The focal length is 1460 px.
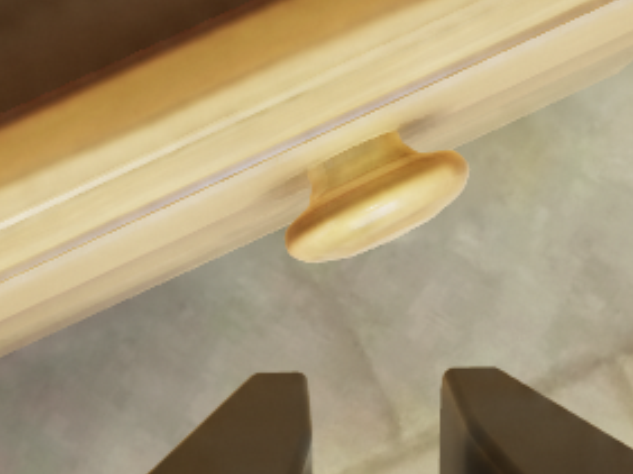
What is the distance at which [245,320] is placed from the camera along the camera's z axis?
100.5cm

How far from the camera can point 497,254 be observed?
101.5 centimetres

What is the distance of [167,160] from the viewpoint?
0.24 metres

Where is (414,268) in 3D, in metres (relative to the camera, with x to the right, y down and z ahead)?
(0.067, 0.022, 1.012)

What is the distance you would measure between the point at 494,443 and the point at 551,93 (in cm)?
73.5

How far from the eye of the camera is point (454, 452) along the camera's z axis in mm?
102

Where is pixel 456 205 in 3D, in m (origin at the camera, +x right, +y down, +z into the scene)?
(0.098, -0.022, 1.017)

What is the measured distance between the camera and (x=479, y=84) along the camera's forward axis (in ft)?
0.98

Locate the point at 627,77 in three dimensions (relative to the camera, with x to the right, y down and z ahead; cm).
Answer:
(21.9, -11.2, 103.0)

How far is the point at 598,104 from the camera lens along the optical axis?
3.371 feet

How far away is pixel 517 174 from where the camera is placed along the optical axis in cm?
102.1

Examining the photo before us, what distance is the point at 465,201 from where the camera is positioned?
1.02 metres

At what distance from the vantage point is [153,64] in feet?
0.79
